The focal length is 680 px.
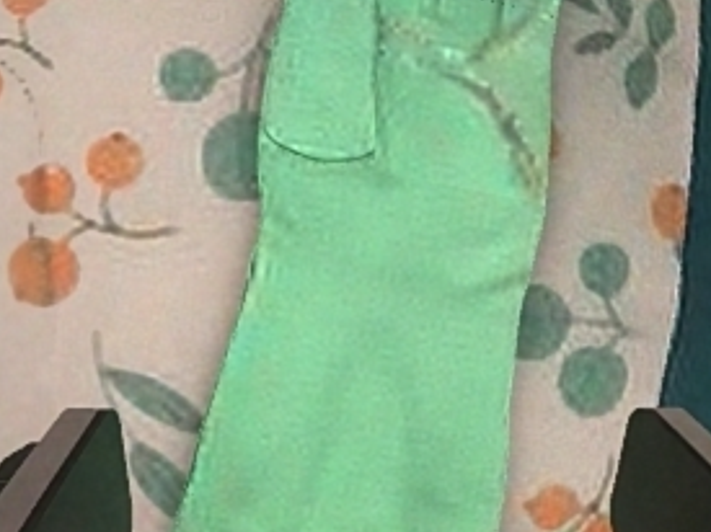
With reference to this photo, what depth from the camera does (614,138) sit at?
10.40 inches

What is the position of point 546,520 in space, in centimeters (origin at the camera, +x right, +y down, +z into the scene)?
(8.3, 10.5, 26.5)

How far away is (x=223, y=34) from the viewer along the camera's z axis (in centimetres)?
24.7

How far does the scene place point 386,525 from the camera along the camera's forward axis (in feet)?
0.817

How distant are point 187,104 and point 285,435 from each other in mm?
130

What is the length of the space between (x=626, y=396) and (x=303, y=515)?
0.143 metres

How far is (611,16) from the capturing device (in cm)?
26.3

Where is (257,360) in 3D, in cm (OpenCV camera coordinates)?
(-3.6, 3.4, 24.2)

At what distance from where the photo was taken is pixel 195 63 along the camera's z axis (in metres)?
0.246

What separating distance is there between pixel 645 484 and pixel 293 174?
0.180m

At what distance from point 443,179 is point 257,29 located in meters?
0.090

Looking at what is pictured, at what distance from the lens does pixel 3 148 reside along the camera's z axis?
23.8cm

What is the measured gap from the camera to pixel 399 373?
0.248 meters

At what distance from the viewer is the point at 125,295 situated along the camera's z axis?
0.245 metres
